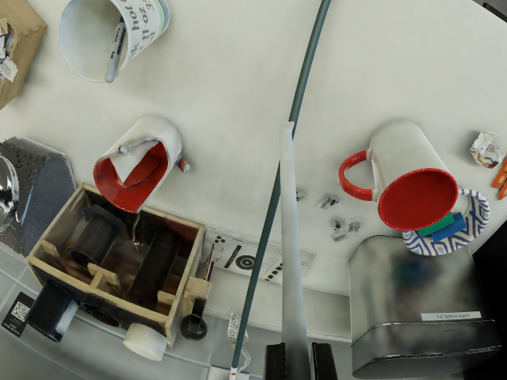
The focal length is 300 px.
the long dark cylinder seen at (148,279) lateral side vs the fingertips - Left.
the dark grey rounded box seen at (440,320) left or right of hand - Right.
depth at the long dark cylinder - 0.424 m.
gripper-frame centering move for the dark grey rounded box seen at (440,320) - Right: 0.231 m and down: 0.210 m.
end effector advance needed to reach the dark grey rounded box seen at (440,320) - 0.210 m.
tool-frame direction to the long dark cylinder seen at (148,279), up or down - Down.
